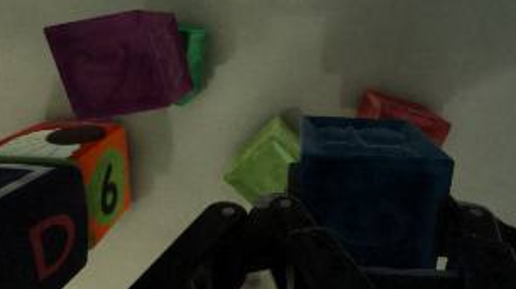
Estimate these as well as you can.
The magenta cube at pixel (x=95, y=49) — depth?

about 19.5 centimetres

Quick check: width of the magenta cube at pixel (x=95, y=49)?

about 7.5 centimetres

